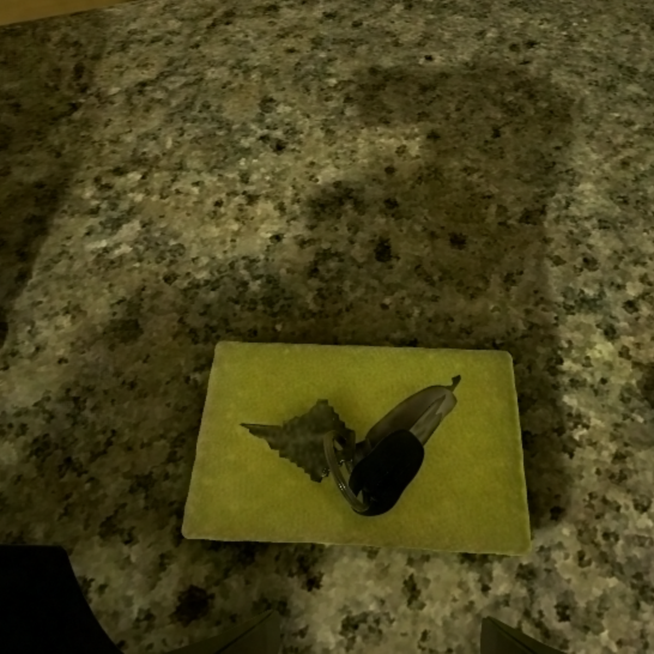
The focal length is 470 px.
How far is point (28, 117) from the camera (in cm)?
26.2
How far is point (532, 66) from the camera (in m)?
0.283
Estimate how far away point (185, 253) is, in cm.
22.4
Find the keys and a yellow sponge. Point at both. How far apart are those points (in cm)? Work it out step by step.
Keys: pixel (391, 450), depth ≈ 16.1 cm
Yellow sponge: pixel (473, 495), depth ≈ 16.0 cm
Difference across the image ≈ 3.2 cm
Depth difference = 16.1 - 16.0 = 0.1 cm
Straight-line distance = √(difference across the image² + depth difference²) = √(3.2² + 0.1²) = 3.2 cm
